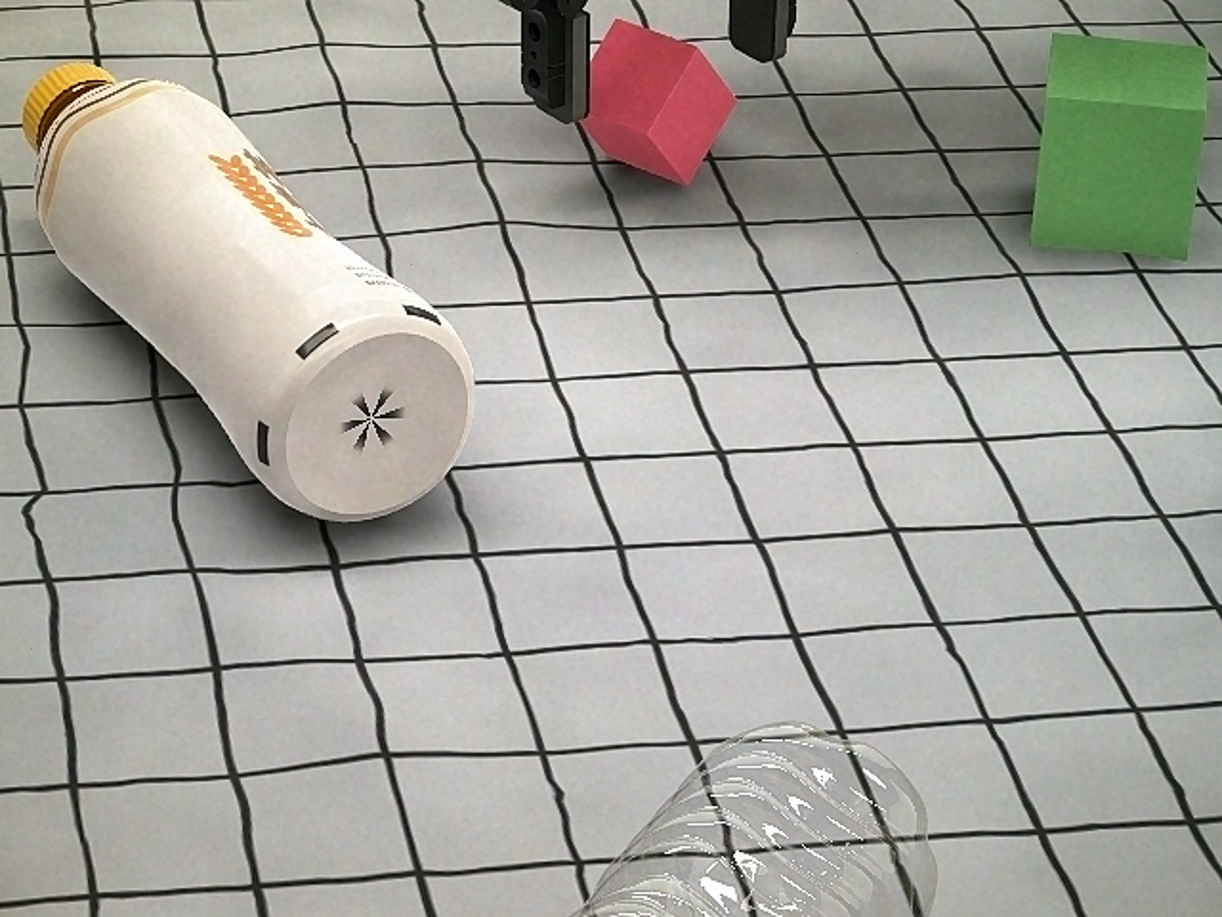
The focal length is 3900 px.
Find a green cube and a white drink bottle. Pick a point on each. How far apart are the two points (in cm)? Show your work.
Green cube: pixel (1144, 140), depth ≈ 120.1 cm
White drink bottle: pixel (337, 335), depth ≈ 102.3 cm
Offset across the image ≈ 24.5 cm
Depth offset = 120.1 - 102.3 = 17.8 cm
Total distance = sqrt(offset across the image^2 + depth offset^2) = sqrt(24.5^2 + 17.8^2) = 30.3 cm
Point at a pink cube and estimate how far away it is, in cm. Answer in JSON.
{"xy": [657, 123], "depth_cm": 122.7}
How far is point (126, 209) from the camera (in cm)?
110.7
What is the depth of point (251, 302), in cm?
105.0
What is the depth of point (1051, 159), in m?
1.209
